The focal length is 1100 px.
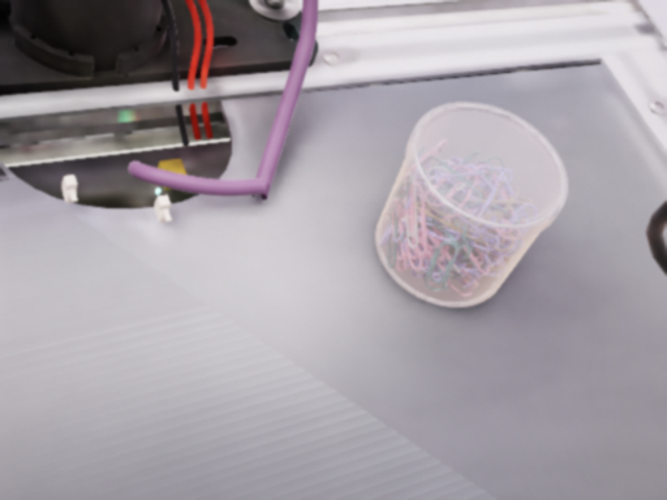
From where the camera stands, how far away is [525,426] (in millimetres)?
412

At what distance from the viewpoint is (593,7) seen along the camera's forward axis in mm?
589

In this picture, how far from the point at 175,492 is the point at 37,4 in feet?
0.657

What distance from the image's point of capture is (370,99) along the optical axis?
19.51 inches

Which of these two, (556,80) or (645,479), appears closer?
(645,479)

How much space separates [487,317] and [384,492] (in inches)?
3.65

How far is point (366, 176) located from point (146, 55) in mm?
105

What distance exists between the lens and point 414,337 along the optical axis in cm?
42.3

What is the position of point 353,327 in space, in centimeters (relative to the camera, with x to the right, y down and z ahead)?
(0.8, 2.9, 41.8)

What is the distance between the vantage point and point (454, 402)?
16.12 inches

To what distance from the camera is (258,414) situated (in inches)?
15.15

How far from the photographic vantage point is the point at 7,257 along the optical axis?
396mm

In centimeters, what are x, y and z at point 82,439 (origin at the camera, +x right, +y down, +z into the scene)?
(-8.2, 6.2, 36.2)

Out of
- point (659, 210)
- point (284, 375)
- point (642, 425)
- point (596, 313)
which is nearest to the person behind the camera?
point (659, 210)

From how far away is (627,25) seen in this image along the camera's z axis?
58.2 centimetres

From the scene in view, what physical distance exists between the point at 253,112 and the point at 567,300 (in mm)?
154

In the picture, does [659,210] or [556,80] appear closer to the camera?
[659,210]

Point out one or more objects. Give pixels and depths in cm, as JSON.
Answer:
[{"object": "small clear jar", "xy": [446, 268], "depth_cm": 41.4}]
